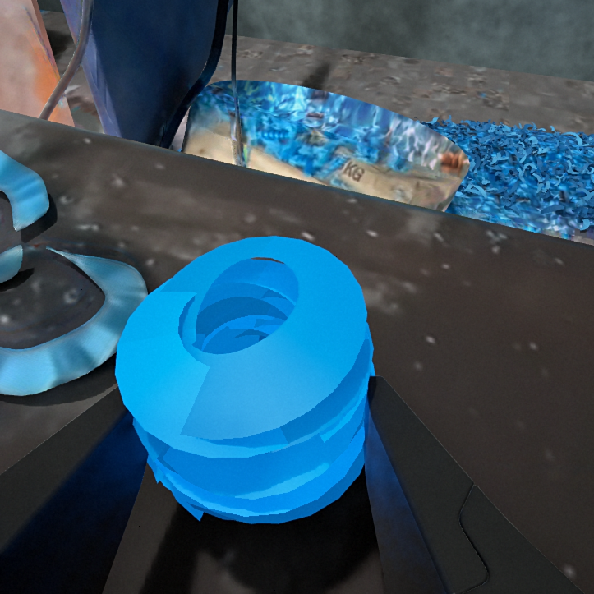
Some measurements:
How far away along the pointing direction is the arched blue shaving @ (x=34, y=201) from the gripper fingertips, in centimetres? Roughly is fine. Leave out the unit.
10
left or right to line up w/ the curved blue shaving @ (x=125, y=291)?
left
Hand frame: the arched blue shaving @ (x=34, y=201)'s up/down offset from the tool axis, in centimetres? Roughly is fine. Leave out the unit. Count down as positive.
-1
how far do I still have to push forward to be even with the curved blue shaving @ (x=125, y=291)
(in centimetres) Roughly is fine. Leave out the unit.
6
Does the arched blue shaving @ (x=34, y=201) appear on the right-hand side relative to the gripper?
no
